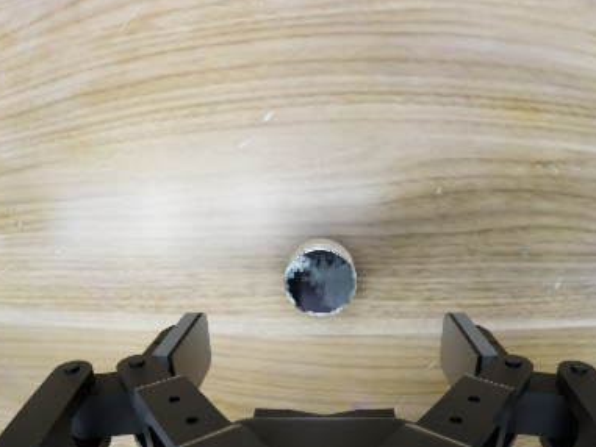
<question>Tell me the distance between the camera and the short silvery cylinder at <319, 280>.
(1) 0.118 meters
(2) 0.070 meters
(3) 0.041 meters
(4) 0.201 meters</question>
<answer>4</answer>
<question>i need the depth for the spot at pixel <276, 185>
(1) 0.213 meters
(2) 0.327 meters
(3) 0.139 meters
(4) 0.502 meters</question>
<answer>1</answer>
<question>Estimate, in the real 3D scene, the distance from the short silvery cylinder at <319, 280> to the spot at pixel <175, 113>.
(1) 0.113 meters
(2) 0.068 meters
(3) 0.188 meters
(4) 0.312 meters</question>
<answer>1</answer>
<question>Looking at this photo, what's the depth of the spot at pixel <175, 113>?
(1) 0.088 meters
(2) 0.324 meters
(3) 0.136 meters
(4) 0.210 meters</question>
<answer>4</answer>
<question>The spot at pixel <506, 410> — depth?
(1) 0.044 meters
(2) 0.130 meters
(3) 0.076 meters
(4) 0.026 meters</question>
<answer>3</answer>
